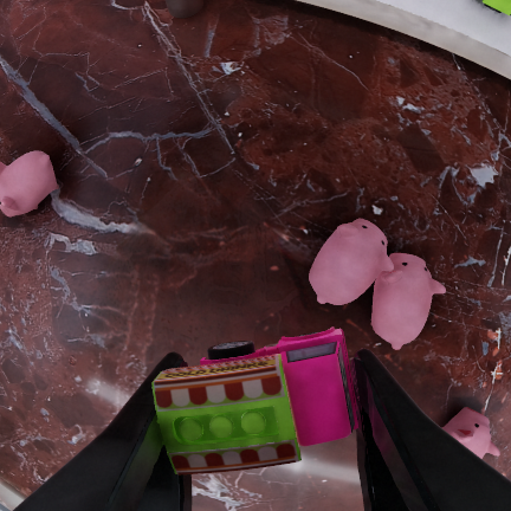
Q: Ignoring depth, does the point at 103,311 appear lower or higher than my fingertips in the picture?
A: higher
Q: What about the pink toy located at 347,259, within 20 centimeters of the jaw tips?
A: yes
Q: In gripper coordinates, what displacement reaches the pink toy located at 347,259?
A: right: 3.7 centimeters, down: 1.3 centimeters, forward: 7.1 centimeters
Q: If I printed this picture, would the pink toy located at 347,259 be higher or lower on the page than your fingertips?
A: higher
